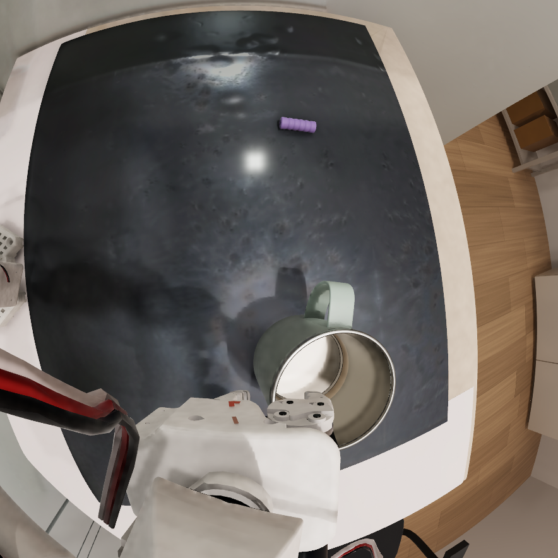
Relative to the camera, the grey-green cup at 295,362 sits at a depth of 24.2 centimeters.
Relative to the camera, pixel 72,150 sits at a depth of 21.5 centimeters.
Relative to the camera, pixel 387,362 sits at a depth of 17.5 centimeters.
Relative to the camera, pixel 7,228 sits at a depth of 19.7 centimeters.
Relative to the camera, pixel 400,379 sits at a depth of 27.6 centimeters.
Relative to the camera, pixel 233,68 sits at a depth of 25.0 centimeters.
